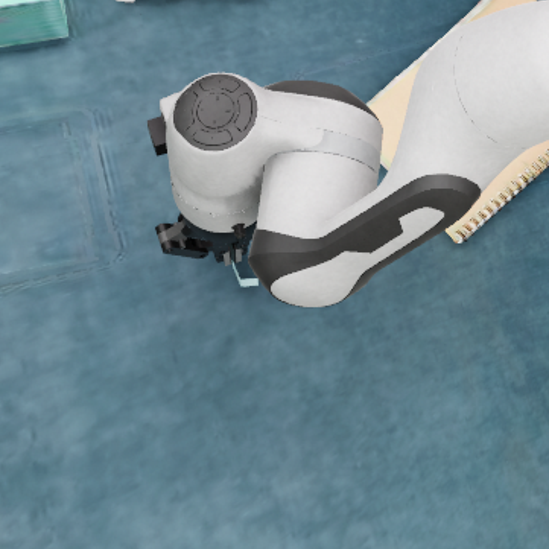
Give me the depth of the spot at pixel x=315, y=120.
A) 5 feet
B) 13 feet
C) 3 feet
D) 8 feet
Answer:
B) 13 feet
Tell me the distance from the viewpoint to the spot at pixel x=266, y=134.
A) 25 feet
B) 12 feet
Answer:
B) 12 feet
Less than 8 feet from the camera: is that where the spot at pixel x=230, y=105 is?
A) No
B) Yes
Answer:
A) No
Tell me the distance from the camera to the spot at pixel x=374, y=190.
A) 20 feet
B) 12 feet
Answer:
B) 12 feet
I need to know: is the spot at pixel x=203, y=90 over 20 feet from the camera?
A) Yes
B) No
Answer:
B) No
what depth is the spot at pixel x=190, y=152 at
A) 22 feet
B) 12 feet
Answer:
B) 12 feet
